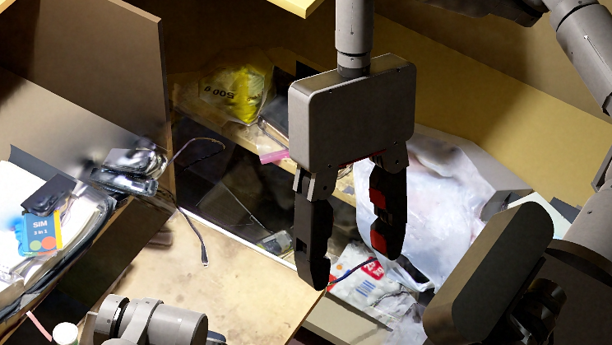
how far the small black box at pixel [43, 202] from point [424, 245]
(Unit: metres) Round it. Just the number.

0.7

What depth does the camera see the white paper at pixel [5, 255] at in metres? Round it. Just the number.

1.6

Measure how far the colorful card at pixel [47, 239] and the yellow snack bag at pixel [232, 74] are from each other. (Unit: metres) Round it. Just the number.

0.6

